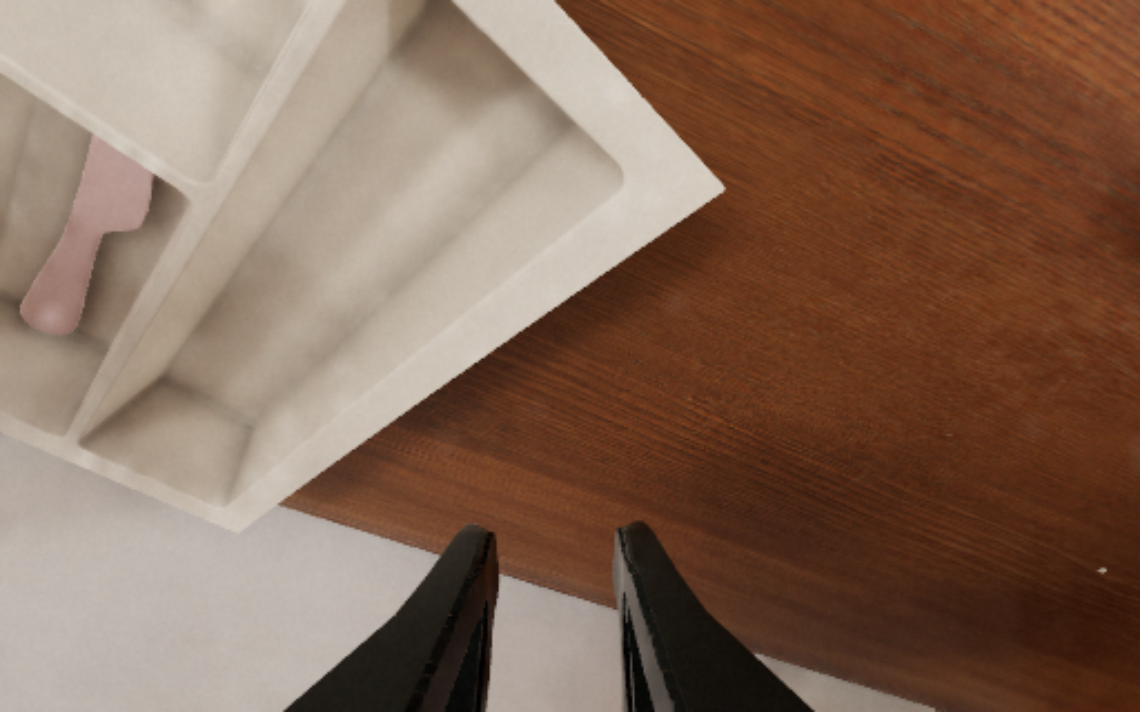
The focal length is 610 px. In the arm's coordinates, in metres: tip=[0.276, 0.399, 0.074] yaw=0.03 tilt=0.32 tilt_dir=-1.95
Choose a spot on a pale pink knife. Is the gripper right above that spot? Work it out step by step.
Pale pink knife: pixel (59, 290)
Where the gripper would land: (597, 275)
Offset right in the picture ~ -0.242 m
Offset up in the picture ~ -0.063 m
Picture right, in the arm's axes = (cos(yaw), sin(yaw)) = (cos(0.03), sin(0.03)) = (1.000, 0.030)
Picture up, in the arm's axes = (-sin(yaw), cos(yaw)) = (-0.030, 1.000)
Move = offset right * picture right + offset up * picture up = -0.242 * (1.000, 0.030) + (-0.063) * (-0.030, 1.000) = (-0.240, -0.070) m
New position = tip + move = (0.276, 0.399) + (-0.240, -0.070) = (0.036, 0.329) m
Length of the move = sqrt((-0.240)**2 + (-0.070)**2) = 0.250 m
Lined up (within 0.02 m)? 0.250 >= 0.02, so no
